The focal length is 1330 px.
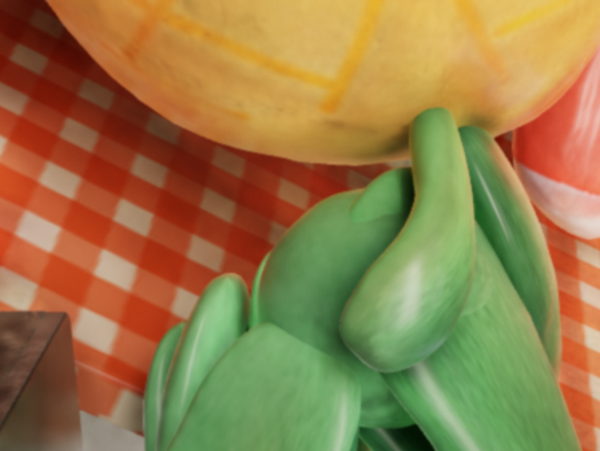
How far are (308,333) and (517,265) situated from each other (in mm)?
25

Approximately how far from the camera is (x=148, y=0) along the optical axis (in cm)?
12.9

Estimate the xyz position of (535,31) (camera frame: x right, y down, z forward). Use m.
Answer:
(0.024, -0.019, 0.133)

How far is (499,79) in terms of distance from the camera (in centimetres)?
13.6

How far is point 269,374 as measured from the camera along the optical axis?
0.13m

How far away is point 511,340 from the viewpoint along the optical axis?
0.445ft

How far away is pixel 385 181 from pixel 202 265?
0.05 m

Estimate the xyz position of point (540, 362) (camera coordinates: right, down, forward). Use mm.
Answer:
(25, 14, 138)

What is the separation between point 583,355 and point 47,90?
90 millimetres

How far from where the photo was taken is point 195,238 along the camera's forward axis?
0.609 feet

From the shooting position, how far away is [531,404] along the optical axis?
0.13m

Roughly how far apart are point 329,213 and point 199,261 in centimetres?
4.9

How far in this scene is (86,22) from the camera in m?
0.14

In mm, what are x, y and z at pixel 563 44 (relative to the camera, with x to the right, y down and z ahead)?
(28, -19, 138)

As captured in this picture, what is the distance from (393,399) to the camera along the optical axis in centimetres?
13.4

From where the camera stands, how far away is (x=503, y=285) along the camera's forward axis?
0.14 m
